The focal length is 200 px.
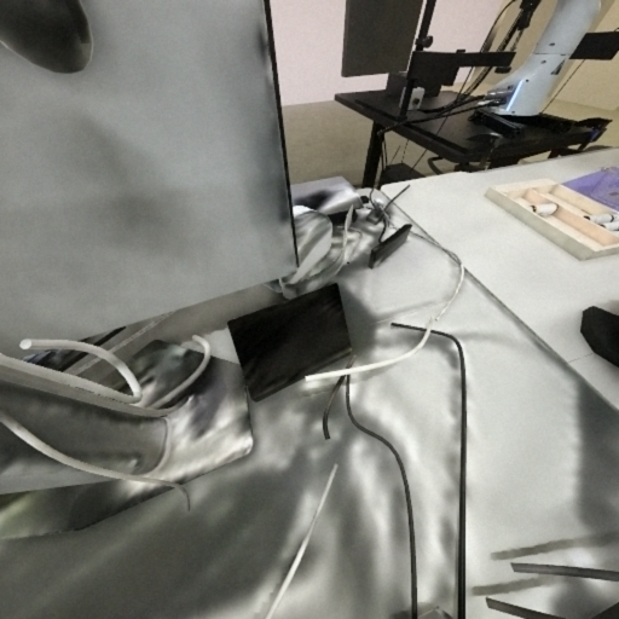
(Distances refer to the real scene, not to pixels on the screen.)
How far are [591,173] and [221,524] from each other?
1.236m

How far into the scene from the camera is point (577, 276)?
38.3 cm

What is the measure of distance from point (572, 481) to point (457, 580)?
165 millimetres

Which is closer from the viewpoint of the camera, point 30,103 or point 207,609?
point 30,103

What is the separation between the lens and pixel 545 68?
66.0 centimetres

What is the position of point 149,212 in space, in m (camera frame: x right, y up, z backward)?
(-0.129, 0.079, -0.161)

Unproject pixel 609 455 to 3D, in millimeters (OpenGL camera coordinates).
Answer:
(342, -166, -227)

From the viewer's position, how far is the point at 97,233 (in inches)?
6.19

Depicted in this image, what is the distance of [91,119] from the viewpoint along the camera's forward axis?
0.117m

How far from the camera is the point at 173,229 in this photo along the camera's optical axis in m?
0.178

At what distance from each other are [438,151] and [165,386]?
3.537 feet

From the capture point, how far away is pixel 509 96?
0.730m

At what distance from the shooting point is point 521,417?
0.251 m

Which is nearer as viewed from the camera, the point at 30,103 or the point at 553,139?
the point at 30,103

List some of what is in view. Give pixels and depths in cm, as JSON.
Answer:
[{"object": "wooden box", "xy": [573, 208], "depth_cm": 51.3}]

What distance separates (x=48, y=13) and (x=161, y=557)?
37.5 cm

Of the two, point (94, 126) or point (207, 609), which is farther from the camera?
point (207, 609)

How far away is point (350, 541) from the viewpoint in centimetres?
19.6
